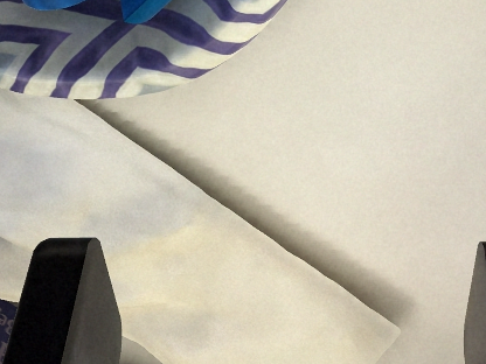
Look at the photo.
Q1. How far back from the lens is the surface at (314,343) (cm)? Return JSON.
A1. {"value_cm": 37.7}

